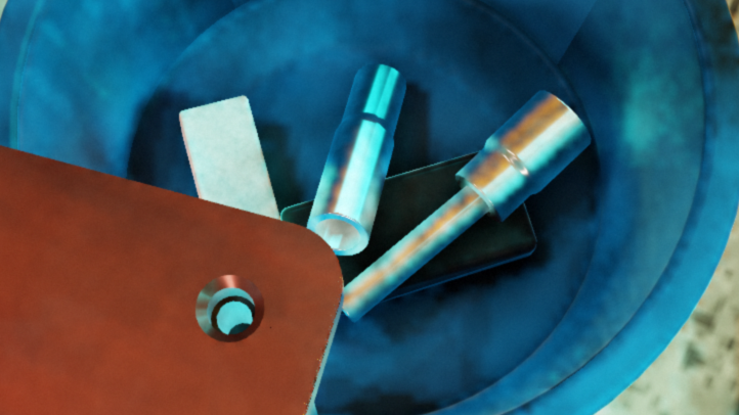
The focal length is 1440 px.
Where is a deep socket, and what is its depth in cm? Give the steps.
Position in the image: (362, 136)
Endpoints: (329, 151), (387, 166)
Span in the image = √((387 − 329)² + (166 − 151)²) = 60 px
Real span ≈ 2.1 cm
Distance from the camera = focal length × real span ÷ span in the image = 1440 × 2.1 ÷ 60 = 50.4 cm
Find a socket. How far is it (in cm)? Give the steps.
Position in the image: (492, 190)
Endpoints: (350, 319), (572, 110)
Span in the image = √((572 − 350)² + (319 − 110)²) = 305 px
Real span ≈ 10.4 cm
Distance from the camera = focal length × real span ÷ span in the image = 1440 × 10.4 ÷ 305 = 49.1 cm
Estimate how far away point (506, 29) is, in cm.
54.9
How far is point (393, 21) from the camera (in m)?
0.556
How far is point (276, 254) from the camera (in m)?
0.267
